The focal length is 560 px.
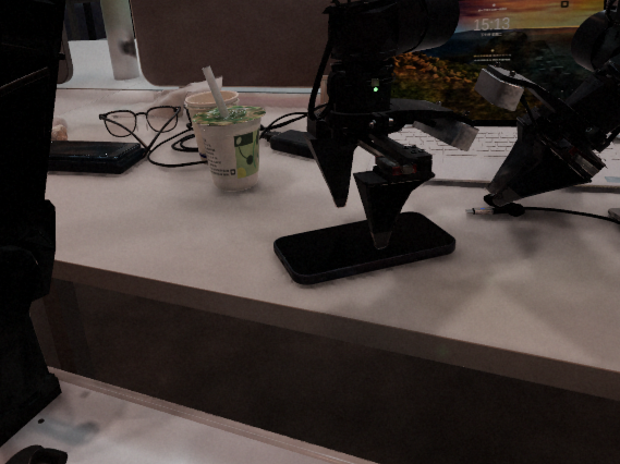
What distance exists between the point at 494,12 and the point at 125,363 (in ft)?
4.120

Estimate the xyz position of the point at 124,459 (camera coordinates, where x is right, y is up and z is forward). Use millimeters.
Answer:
(-114, -137, 341)

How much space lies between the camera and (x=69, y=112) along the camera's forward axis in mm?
1136

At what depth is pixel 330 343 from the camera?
161.7 centimetres

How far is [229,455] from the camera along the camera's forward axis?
0.344 meters

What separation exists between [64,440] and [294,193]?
0.418 meters

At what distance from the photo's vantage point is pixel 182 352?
5.208ft

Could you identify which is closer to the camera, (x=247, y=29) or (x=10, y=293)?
(x=10, y=293)

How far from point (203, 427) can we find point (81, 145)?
2.017ft

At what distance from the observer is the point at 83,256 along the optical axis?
0.576 m

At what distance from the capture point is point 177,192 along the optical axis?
0.722m

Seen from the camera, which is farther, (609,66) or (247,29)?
(247,29)

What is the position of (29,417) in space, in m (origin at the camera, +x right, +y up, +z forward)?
(-0.190, -0.124, 0.367)

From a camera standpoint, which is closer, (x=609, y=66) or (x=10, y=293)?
(x=10, y=293)

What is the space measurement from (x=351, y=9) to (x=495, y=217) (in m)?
0.291

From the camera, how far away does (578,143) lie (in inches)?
21.88

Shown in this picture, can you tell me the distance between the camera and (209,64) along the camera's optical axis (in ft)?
3.891
